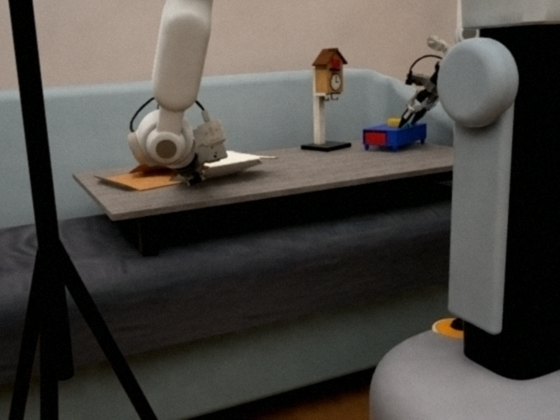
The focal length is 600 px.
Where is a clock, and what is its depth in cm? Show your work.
Pixel: (327, 77)
Opposite edges: (324, 93), (332, 47)
Apparent span = sqrt((332 - 324)**2 + (93 - 47)**2) = 47 px
Actual span ~ 12.5 cm
Distance = focal length * actual span / apparent span = 600 * 12.5 / 47 = 159.6 cm
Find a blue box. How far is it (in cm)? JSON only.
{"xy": [393, 134], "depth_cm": 161.8}
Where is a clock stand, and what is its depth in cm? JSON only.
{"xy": [317, 139], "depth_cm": 176.3}
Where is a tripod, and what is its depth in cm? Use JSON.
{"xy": [52, 367], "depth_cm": 75.1}
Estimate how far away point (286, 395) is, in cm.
152.1
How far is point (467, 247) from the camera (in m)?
1.050
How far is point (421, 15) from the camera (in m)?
2.312
